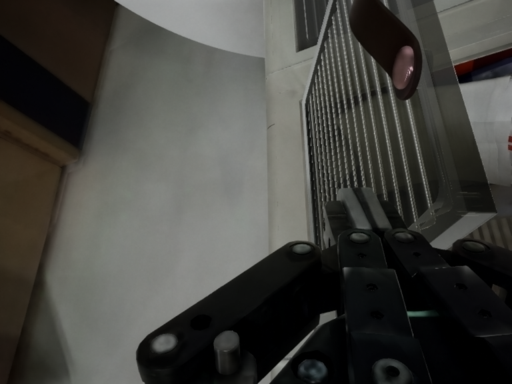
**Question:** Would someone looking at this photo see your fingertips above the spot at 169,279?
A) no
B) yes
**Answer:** B

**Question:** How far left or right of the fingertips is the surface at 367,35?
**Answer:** 0.6 centimeters right

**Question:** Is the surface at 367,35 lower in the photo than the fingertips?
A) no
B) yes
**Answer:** A

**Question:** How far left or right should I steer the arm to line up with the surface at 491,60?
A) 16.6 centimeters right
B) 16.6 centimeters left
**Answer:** A

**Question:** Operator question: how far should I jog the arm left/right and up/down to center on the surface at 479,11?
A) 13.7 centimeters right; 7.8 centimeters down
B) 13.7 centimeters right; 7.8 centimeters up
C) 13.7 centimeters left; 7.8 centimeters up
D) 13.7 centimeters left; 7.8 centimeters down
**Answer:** B

